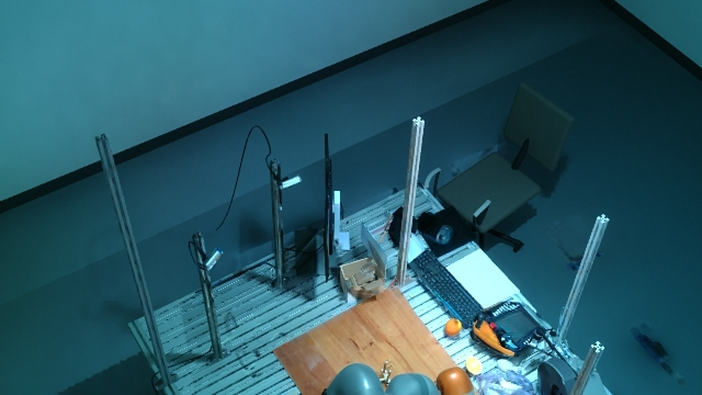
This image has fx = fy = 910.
Tell me the distance from the viewpoint to the white paper sheet at (476, 274).
Options: 3.99 m | 12.84 m | 7.15 m
3.99 m
Give the depth of the black keyboard at (423, 264) relative to the camera.
Options: 6.82 m | 3.99 m
3.99 m
please estimate depth for the screen at (317, 264)
Options: 6.10 m | 9.34 m | 3.99 m
3.99 m
